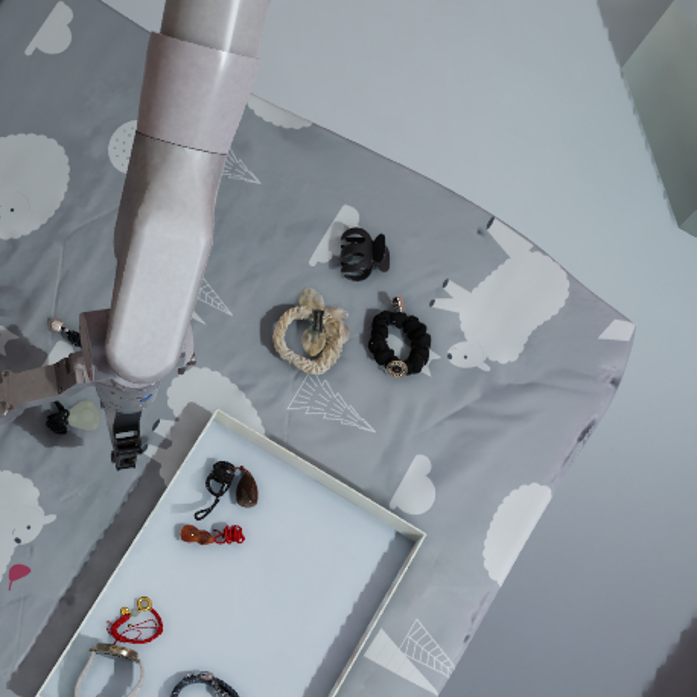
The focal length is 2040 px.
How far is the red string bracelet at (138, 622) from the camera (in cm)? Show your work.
Real span ~ 4.9 cm
Opposite edges: (112, 637), (156, 613)
Span in the image = sqrt((156 - 112)**2 + (637 - 613)**2) = 50 px
Distance from the camera = focal length * real span / span in the image = 2040 * 4.9 / 50 = 199.9 cm
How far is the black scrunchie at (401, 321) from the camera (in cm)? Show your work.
Real span ~ 7.1 cm
Opposite edges: (376, 315), (425, 365)
Span in the image = sqrt((425 - 376)**2 + (365 - 315)**2) = 70 px
Distance from the camera = focal length * real span / span in the image = 2040 * 7.1 / 70 = 206.9 cm
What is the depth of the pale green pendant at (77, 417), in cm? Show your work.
Real span ~ 5.1 cm
Opposite edges: (47, 417), (100, 417)
Span in the image = 100 - 47 = 53 px
Distance from the camera = focal length * real span / span in the image = 2040 * 5.1 / 53 = 196.3 cm
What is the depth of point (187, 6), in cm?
160.8
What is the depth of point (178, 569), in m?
1.971
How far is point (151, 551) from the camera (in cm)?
197.3
